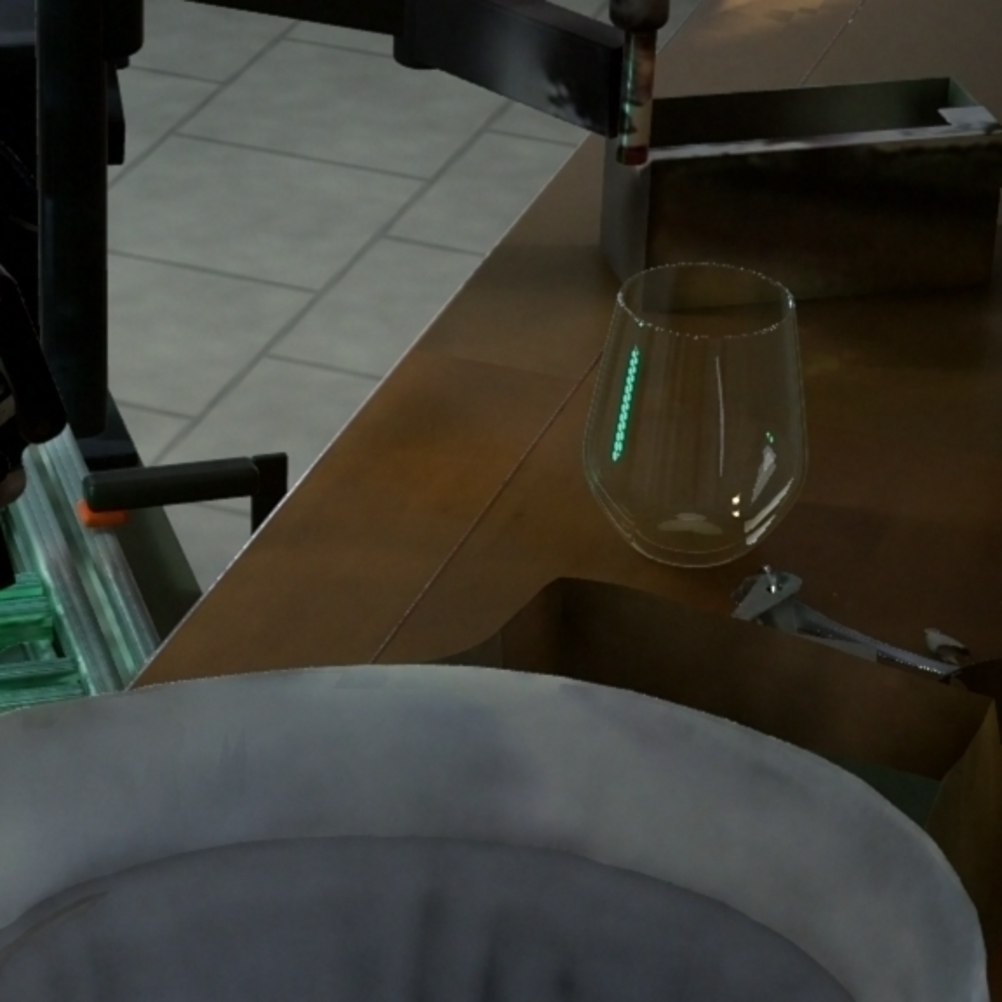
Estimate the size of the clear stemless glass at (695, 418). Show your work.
Actual size ≈ 12.3 cm
Edge pixels: (695, 263), (695, 566)
Apparent size = 566 - 263 = 303 px
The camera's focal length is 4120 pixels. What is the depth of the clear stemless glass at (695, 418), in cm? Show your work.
Depth = focal length · actual size / apparent size = 4120 · 12.3 / 303 = 167.2 cm
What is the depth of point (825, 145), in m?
1.852
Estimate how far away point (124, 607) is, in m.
1.760
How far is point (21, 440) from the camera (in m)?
1.175
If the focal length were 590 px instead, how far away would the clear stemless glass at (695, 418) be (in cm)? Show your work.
Depth = focal length · actual size / apparent size = 590 · 12.3 / 303 = 24.0 cm
